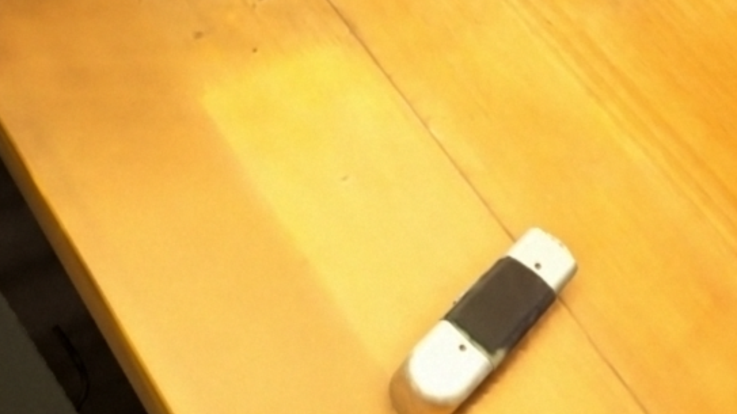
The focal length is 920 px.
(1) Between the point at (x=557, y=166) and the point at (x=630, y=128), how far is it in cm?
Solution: That's roughly 4.6 cm.
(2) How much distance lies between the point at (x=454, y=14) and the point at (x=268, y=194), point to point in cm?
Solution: Around 13.2 cm, point to point.
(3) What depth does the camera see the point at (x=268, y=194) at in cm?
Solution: I'd say 33.0 cm.
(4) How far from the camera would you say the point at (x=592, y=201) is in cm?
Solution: I'd estimate 36.9 cm.
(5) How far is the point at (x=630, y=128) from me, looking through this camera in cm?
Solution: Around 39.6 cm.
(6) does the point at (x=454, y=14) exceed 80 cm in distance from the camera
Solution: no
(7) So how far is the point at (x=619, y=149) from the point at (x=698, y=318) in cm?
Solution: Close to 7.9 cm.
